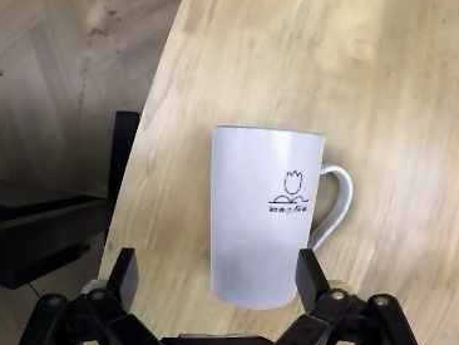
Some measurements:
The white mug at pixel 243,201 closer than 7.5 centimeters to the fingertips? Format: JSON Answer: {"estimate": true}
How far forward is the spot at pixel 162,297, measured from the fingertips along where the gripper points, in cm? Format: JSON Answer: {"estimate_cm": 9.3}
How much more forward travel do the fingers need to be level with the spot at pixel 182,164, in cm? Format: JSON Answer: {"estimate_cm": 13.1}
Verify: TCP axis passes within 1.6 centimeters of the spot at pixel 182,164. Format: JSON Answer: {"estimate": false}
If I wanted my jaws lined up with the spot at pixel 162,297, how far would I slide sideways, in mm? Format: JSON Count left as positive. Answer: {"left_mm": 52}
